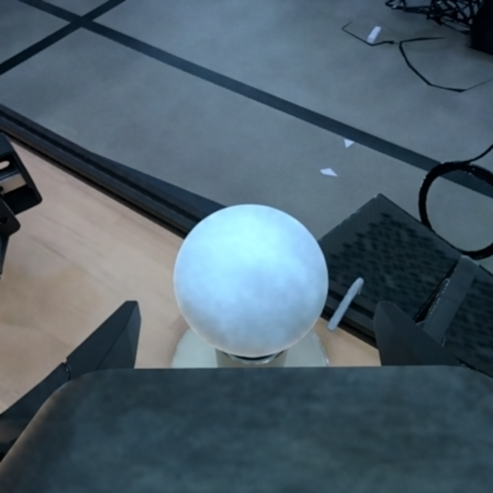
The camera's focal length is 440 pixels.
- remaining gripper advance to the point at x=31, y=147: 0.261m
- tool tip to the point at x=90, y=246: 0.224m
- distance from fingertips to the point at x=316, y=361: 0.132m
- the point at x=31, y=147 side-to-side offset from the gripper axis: 0.197m to the left
